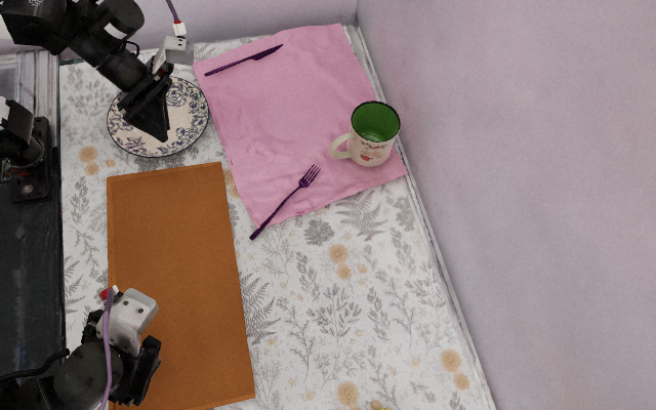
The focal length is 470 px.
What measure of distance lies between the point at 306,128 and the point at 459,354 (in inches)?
22.55

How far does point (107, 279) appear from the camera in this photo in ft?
2.931

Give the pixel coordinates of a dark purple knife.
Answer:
[256, 56]

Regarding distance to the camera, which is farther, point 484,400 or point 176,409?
point 484,400

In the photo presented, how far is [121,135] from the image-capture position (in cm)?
101.2

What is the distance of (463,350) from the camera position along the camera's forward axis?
0.899 m

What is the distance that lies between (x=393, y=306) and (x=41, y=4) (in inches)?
29.45

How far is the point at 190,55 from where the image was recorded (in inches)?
28.70

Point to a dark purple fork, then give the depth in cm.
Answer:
(303,185), 100.3 cm

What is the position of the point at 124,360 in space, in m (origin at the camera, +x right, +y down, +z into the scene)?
(-0.255, 0.194, 0.587)

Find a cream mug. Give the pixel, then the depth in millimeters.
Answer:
(374, 132), 1064 millimeters

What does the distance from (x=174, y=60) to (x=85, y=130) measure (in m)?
0.424

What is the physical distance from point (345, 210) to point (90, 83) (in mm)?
661

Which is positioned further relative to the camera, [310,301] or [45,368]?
[310,301]

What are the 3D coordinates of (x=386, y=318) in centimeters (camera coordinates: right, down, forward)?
(11.3, 21.7, 89.9)

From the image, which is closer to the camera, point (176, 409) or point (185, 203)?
point (176, 409)

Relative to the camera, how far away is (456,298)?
0.942m

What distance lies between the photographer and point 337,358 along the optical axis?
861 millimetres

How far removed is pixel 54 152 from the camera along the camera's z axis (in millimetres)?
1008

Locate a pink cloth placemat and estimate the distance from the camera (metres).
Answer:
(261, 148), 1.026 metres

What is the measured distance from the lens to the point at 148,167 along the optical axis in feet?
3.282
